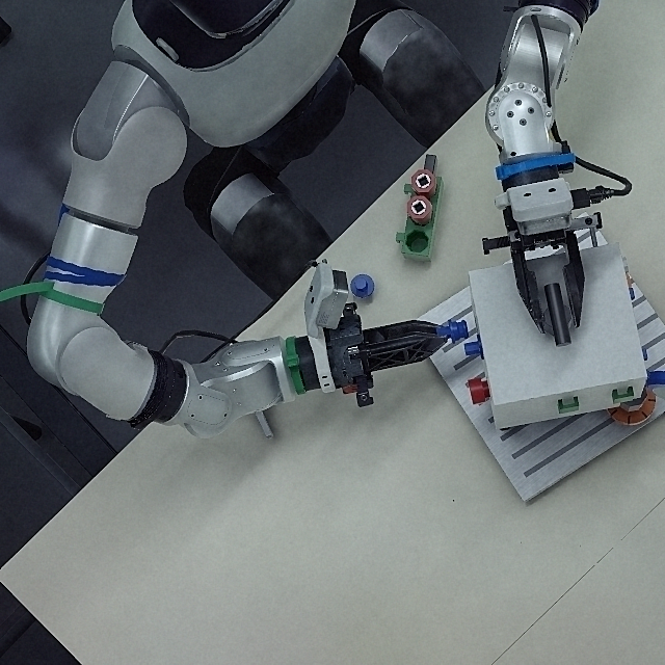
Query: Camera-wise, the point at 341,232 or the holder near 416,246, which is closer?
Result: The holder near 416,246.
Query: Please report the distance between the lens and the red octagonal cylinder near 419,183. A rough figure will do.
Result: 1.8 m.
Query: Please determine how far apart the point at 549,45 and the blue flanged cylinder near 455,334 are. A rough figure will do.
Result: 0.3 m.
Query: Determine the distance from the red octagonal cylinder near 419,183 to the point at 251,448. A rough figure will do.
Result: 0.3 m.
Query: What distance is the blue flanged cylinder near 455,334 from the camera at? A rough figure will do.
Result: 1.7 m.
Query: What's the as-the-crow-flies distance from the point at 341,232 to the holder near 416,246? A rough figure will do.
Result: 0.8 m.
